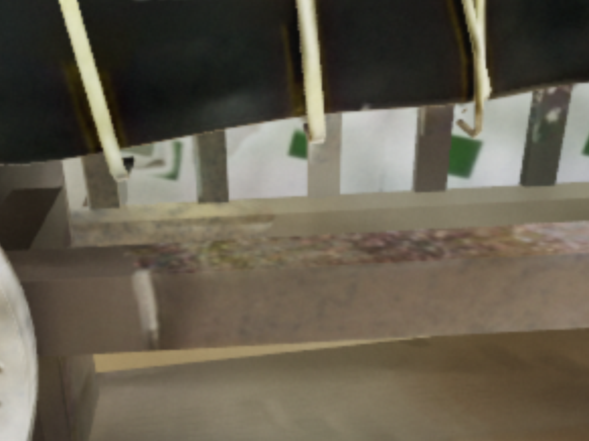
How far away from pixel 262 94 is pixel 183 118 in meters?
0.014

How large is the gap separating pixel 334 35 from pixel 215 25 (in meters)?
0.020

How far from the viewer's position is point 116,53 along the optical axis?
0.312 ft

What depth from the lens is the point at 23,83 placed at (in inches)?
3.70

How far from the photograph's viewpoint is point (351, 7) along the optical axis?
10.2cm

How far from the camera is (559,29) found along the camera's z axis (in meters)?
0.121

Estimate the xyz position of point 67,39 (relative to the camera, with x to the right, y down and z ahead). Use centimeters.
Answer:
(-3.5, -2.8, 9.2)

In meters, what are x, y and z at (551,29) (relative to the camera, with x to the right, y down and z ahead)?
(0.047, -0.036, 0.120)

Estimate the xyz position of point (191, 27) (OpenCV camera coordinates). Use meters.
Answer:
(-0.016, -0.031, 0.096)

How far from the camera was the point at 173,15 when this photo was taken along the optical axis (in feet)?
0.311

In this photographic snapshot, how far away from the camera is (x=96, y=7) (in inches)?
3.60

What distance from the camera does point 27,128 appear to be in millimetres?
97

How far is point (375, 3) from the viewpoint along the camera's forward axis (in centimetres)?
10.3

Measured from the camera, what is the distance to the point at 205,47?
98 millimetres
